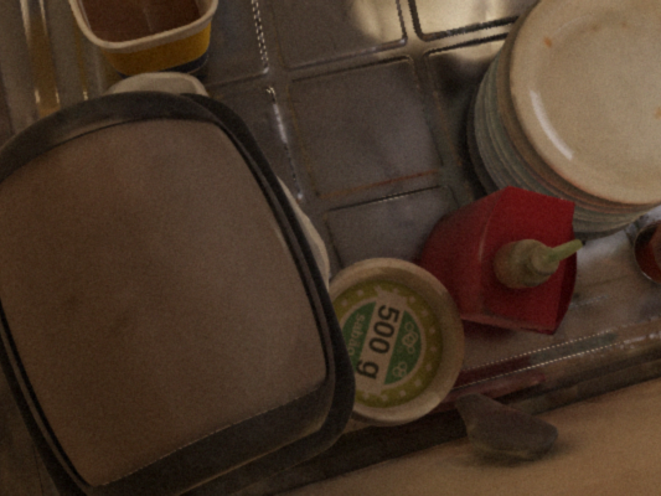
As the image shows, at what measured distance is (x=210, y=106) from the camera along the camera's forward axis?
44.2cm

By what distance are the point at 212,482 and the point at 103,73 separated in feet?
1.33

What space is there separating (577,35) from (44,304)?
1.570 ft

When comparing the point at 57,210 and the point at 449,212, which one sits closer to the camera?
the point at 57,210

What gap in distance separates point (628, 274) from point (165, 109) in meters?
0.50

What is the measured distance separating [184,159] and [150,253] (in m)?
0.06

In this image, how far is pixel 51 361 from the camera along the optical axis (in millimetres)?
351

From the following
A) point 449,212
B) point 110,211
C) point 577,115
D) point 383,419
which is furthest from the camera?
point 449,212

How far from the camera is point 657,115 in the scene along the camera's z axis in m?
0.61

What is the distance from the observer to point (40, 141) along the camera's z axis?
13.29 inches

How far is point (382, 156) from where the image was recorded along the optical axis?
0.68 m

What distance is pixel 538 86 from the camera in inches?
23.38

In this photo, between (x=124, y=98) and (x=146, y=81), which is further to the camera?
(x=146, y=81)

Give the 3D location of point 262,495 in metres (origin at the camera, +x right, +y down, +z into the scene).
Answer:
(-0.054, 0.196, 0.574)

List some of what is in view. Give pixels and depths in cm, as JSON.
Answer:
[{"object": "grey utensil", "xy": [497, 429], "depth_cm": 49.6}, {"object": "bin lid", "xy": [156, 200], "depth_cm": 34.0}]

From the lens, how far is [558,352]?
0.66 m

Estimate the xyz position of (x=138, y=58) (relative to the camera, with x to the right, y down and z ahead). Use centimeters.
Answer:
(-15.5, -15.3, 58.5)

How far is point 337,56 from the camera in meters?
0.69
